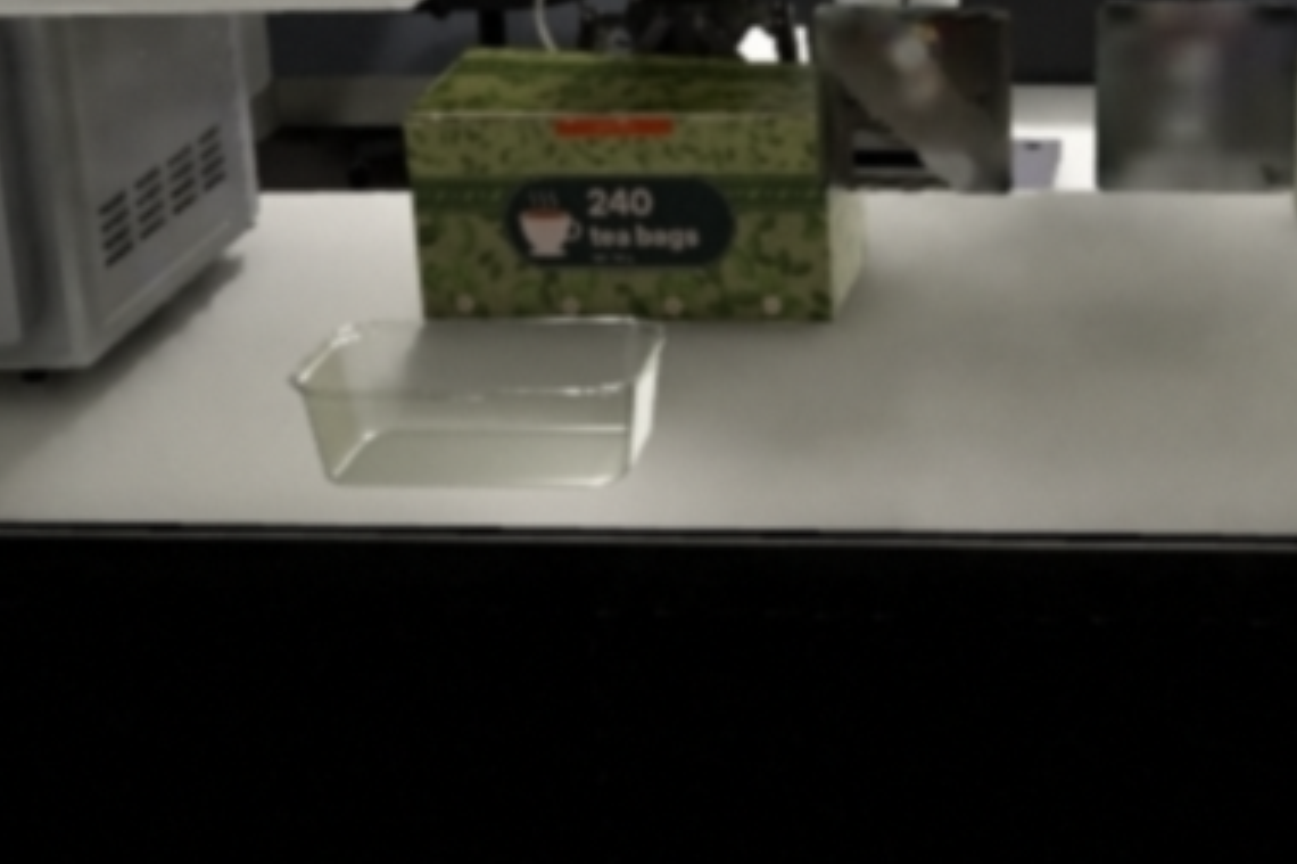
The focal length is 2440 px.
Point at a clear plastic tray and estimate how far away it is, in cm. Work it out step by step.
Pixel: (462, 414)
Endpoints: (304, 402), (651, 402)
Size in pixels = 651 - 304 = 347 px
Physical size ≈ 16.8 cm
Distance = focal length × physical size / size in pixels = 2440 × 16.8 / 347 = 118.1 cm
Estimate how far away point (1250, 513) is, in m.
1.13
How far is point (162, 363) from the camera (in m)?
1.39
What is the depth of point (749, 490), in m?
1.18
